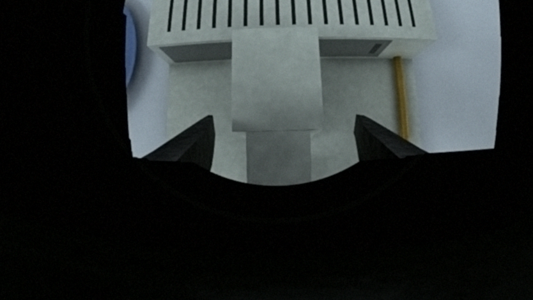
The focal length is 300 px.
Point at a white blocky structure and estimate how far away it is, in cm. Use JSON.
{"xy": [284, 102], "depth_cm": 13.3}
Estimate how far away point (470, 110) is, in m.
0.307
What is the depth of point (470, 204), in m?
0.017
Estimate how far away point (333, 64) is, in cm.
26.7
